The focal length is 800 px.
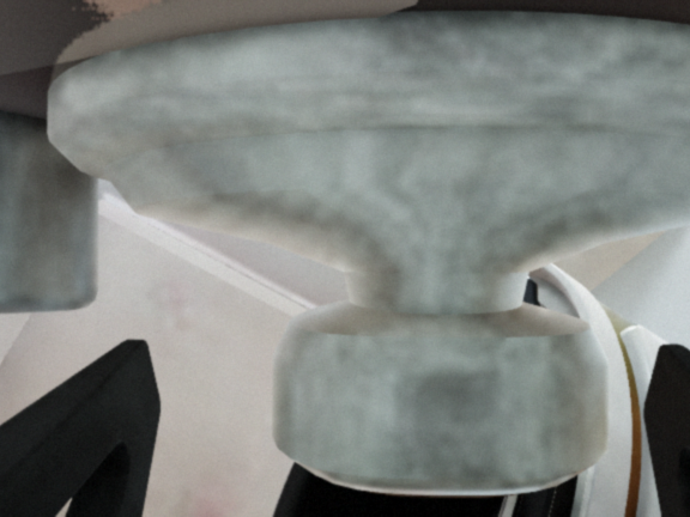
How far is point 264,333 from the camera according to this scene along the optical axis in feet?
2.361

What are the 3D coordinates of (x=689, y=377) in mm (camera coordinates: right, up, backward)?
(44, -15, -100)

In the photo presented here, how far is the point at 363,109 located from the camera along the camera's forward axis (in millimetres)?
70

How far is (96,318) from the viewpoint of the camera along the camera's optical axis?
0.631m

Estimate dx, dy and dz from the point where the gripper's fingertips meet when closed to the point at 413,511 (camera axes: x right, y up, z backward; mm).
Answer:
(33, -135, -360)

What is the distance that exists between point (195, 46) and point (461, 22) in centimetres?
2.4

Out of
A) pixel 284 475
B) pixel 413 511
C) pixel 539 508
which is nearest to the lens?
pixel 539 508

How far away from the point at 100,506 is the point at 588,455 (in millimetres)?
64

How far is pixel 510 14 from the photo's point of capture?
0.066 m

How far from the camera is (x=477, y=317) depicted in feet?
0.255

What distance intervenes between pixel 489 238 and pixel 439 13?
22mm

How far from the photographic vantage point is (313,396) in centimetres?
7.8

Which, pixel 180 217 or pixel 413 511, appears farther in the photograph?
pixel 413 511

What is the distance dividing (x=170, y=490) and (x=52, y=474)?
518mm

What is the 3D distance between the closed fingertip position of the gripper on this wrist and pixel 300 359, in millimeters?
39

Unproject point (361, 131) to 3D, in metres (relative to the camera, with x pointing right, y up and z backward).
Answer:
(0.001, 0.012, -0.073)

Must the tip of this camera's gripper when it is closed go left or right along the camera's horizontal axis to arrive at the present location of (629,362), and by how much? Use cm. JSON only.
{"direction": "right", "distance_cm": 10.2}

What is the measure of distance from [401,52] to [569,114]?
0.052 feet

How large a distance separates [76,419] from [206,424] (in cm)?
55.2

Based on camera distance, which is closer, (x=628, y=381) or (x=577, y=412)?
(x=577, y=412)

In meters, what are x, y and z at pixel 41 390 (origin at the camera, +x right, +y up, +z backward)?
(-0.212, -0.093, -0.569)

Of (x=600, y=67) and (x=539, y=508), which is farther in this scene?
(x=539, y=508)

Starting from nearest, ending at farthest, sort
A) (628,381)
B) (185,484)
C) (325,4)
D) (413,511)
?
(325,4)
(628,381)
(413,511)
(185,484)

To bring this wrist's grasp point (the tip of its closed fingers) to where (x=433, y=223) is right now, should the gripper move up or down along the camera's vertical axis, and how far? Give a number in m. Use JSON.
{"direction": "up", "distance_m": 0.020}

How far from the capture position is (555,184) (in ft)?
0.242

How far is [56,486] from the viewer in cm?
8.7

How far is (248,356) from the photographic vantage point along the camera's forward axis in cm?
69.3
